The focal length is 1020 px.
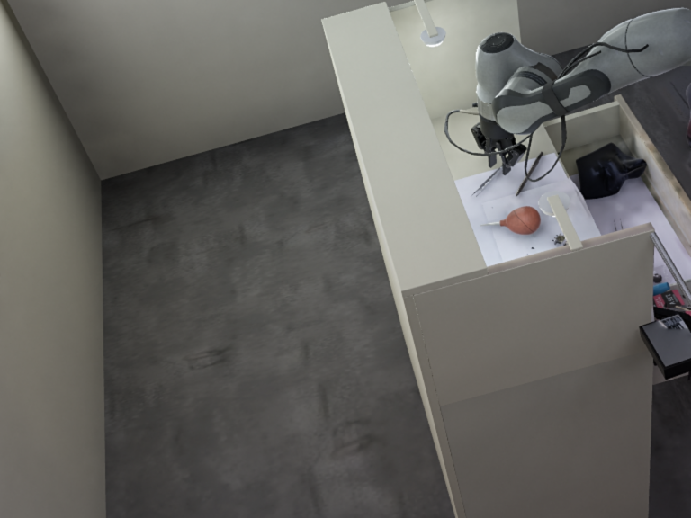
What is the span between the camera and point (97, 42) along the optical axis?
11.417 ft

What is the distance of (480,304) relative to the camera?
1.748m

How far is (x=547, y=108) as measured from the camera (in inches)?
75.66

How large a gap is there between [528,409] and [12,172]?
5.487ft

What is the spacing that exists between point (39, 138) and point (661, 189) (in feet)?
6.336

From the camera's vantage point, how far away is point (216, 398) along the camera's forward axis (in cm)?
309.0

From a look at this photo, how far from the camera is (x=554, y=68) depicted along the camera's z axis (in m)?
2.006

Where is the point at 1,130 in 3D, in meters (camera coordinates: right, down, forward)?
(-0.979, -0.365, 2.900)

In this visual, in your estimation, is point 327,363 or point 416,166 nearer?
point 416,166

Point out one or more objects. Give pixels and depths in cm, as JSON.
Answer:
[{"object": "red rubber blower", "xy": [531, 218], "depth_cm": 213.7}]

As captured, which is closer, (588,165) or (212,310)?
(588,165)

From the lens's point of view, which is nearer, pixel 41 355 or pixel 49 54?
pixel 41 355

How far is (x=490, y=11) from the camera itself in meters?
2.306

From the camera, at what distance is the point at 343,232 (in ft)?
11.331

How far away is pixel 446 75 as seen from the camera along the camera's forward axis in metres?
2.413

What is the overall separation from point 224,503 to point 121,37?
1.631 m

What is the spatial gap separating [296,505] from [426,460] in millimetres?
376

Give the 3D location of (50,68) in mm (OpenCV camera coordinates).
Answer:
(-1017, -657, 3520)
